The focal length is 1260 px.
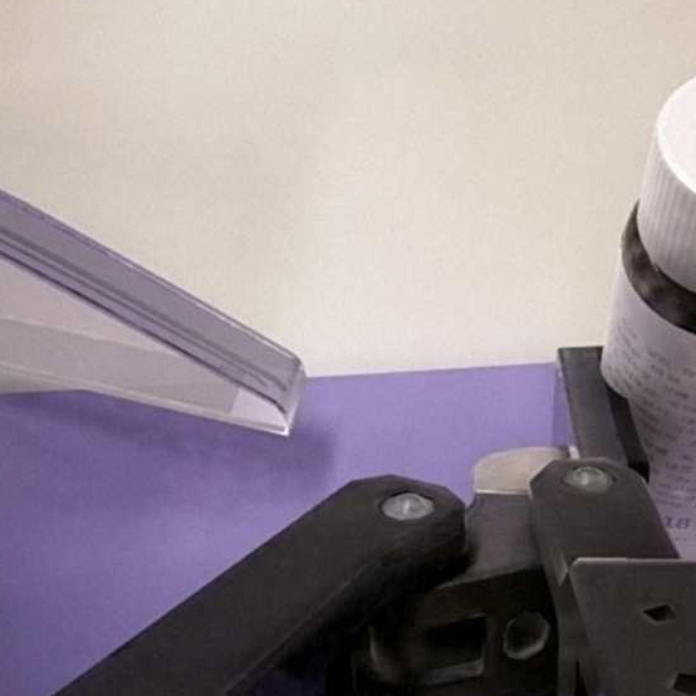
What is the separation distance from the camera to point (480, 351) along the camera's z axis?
0.214 meters

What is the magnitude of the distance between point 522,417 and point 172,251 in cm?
7.1

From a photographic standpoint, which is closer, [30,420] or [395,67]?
[30,420]

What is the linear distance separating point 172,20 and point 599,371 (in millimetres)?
144

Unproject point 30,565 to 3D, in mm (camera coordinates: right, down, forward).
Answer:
(-48, 33, 196)

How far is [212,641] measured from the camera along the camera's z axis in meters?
0.102

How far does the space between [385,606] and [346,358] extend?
9.9 centimetres

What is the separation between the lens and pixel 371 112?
0.246m

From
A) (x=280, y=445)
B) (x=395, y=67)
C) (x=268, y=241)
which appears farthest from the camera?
(x=395, y=67)

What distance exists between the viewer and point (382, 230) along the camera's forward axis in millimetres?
230

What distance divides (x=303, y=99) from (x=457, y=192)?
0.038 m

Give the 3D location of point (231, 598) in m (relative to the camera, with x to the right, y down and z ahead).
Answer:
(-0.010, 0.021, 0.107)

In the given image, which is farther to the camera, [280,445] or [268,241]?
[268,241]

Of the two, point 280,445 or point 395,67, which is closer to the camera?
point 280,445

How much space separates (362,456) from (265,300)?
0.037 m

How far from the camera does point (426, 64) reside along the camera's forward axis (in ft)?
0.829

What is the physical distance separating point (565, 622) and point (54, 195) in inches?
6.32

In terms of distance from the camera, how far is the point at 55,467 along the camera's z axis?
0.205 metres

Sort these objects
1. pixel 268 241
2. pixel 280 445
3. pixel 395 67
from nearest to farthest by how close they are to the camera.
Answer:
pixel 280 445 < pixel 268 241 < pixel 395 67

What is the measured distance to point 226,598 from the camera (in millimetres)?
107

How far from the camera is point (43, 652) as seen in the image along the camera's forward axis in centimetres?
18.8

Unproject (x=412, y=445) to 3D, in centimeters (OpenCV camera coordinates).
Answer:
(1.0, 1.6, 20.3)

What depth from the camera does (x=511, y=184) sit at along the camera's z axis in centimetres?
23.4
